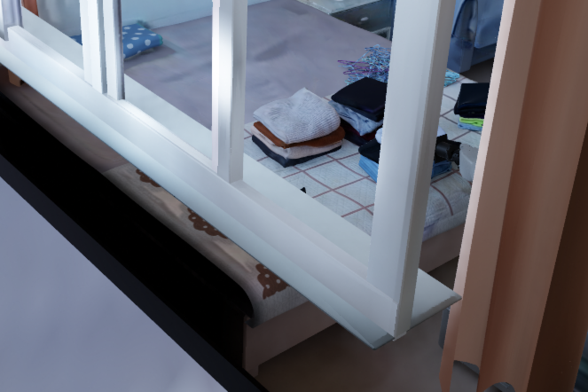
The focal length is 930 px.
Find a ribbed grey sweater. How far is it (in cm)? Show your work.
Location: (308, 109)
Edge pixels: (269, 131), (330, 104)
Size in pixels = sqrt((330 - 269)**2 + (131 - 104)**2) = 67 px
Actual size ~ 27.9 cm
Distance from the camera = focal length * actual size / size in pixels = 930 * 27.9 / 67 = 387.3 cm
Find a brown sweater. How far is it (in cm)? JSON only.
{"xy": [333, 136], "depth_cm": 378.5}
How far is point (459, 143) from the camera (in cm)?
367.6
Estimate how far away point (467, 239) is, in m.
2.275
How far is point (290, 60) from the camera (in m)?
4.616
